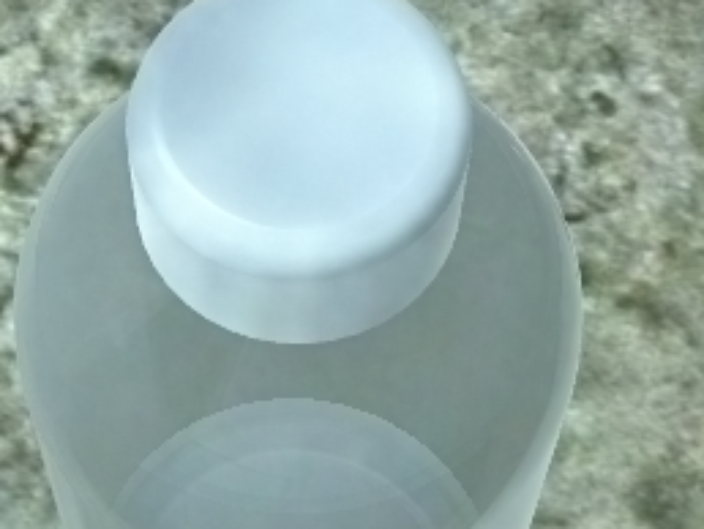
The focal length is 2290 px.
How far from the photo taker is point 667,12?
1.261ft

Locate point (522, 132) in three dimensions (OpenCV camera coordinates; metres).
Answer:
(0.027, -0.021, 0.374)

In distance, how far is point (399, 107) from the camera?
0.20 meters

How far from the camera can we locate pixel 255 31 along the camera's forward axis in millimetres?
199

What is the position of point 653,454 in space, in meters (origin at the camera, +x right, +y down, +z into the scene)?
(0.046, 0.029, 0.352)

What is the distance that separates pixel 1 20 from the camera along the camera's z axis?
1.241 ft

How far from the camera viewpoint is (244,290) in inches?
7.74

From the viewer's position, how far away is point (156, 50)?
0.653 ft

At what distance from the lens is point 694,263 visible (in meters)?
0.36

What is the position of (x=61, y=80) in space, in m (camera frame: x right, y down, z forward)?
(-0.048, -0.030, 0.374)

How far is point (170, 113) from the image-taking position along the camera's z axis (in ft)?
0.64

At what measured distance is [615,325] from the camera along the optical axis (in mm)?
360
